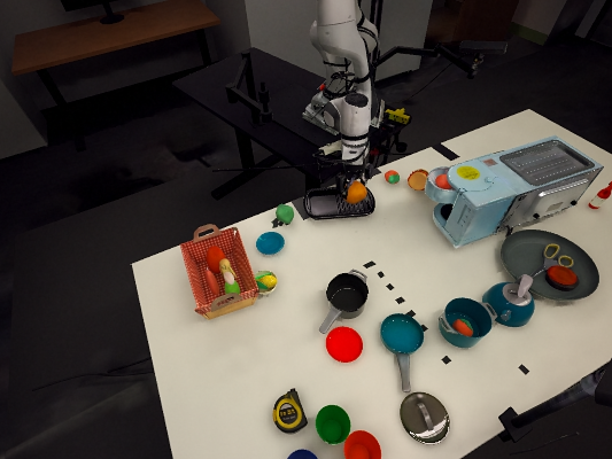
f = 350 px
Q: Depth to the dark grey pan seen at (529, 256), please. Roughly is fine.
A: Close to 114cm.
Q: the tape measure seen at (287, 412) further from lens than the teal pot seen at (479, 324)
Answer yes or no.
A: no
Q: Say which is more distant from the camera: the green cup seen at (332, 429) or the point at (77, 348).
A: The point at (77, 348).
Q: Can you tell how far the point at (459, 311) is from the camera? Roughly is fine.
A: It's 101cm away.
